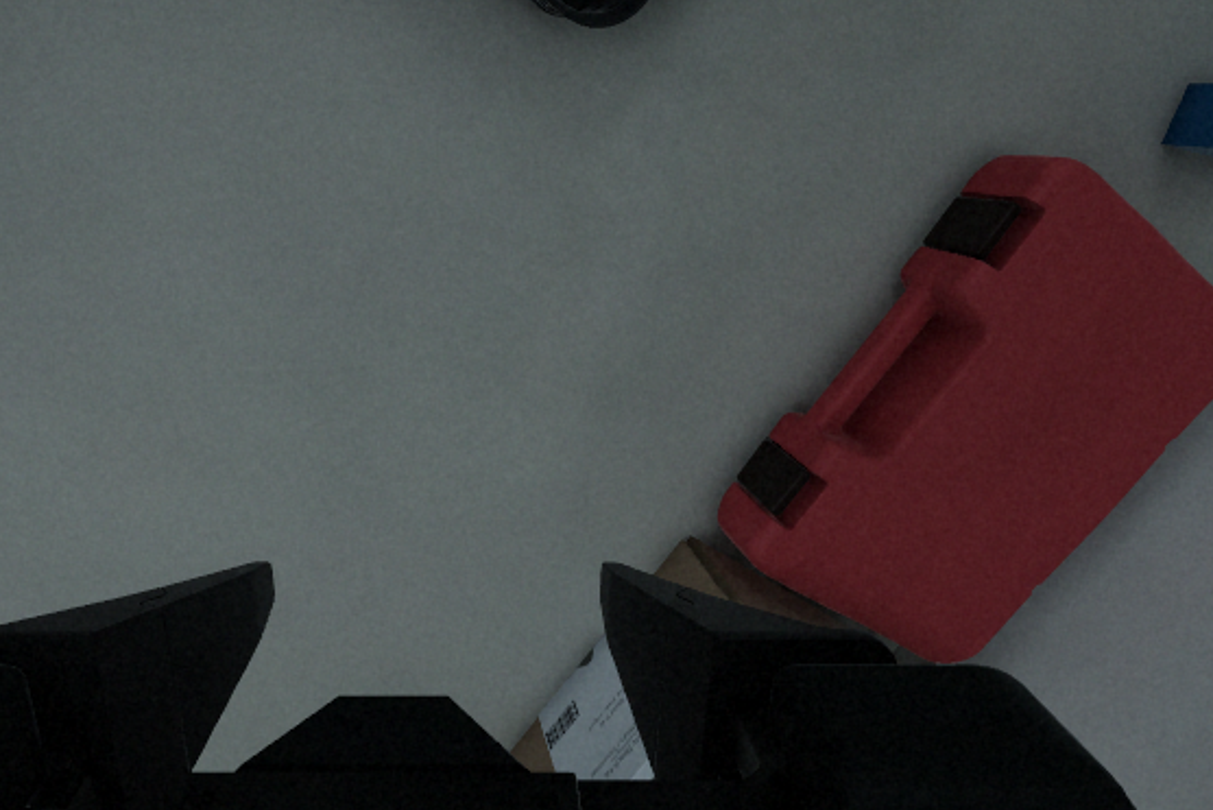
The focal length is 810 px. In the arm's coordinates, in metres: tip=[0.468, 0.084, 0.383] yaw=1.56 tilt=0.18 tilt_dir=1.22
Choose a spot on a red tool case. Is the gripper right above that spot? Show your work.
Red tool case: at (1009, 439)
Spot straight below the gripper: (384, 297)
Error right in the picture ≈ 0.365 m
Error up in the picture ≈ -0.086 m
Picture right, in the arm's axes = (cos(yaw), sin(yaw)) = (cos(1.56), sin(1.56)) = (0.011, 1.000)
Picture up, in the arm's axes = (-sin(yaw), cos(yaw)) = (-1.000, 0.011)
Move = error right * picture right + error up * picture up = 0.365 * (0.011, 1.000) + (-0.086) * (-1.000, 0.011) = (0.090, 0.364) m
Goal = tip + move = (0.468, 0.084) + (0.090, 0.364) = (0.558, 0.448) m
Distance to move = sqrt(0.090^2 + 0.364^2) = 0.375 m
Lined up (within 0.02 m)? 0.375 >= 0.02, so no
